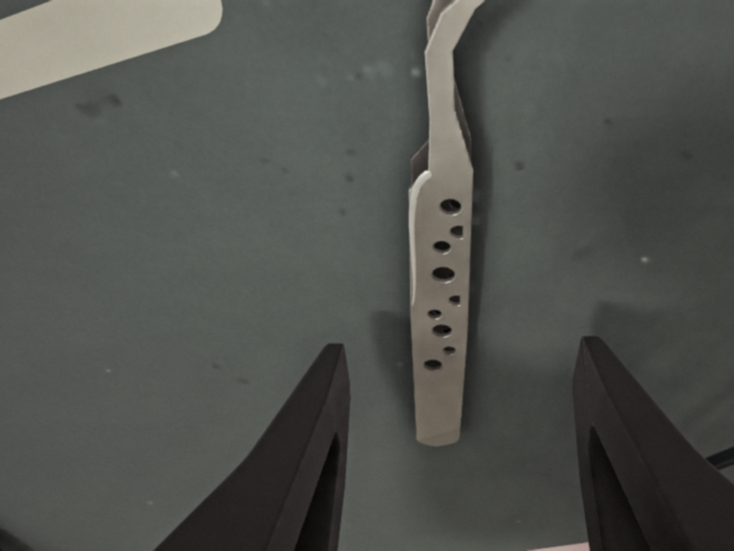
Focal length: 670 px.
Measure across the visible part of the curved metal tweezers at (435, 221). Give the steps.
True size ≈ 1.0 cm
Edges: (409, 220), (470, 223)
Size in the image = √((470 − 409)² + (223 − 220)²) = 61 px
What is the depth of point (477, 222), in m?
0.120
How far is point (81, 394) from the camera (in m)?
0.154
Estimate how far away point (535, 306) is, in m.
0.134
